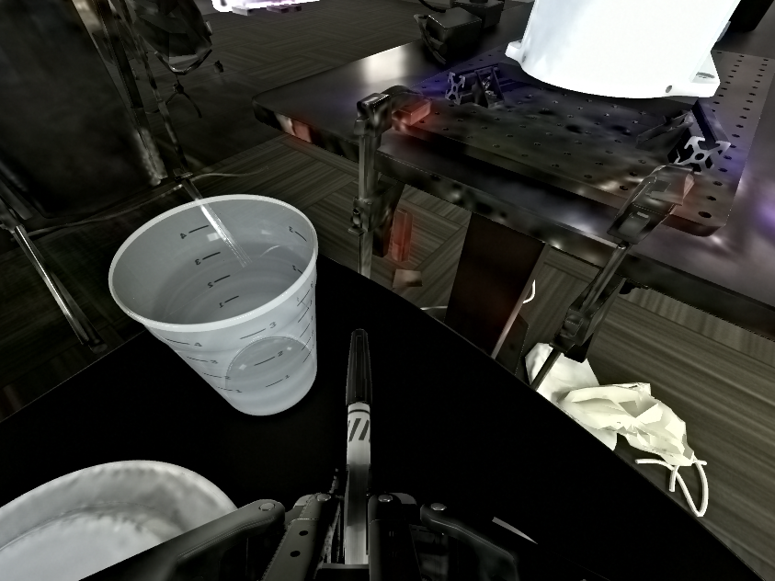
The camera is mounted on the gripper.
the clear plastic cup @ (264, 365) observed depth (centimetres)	17.5
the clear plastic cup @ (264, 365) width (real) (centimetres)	11.1
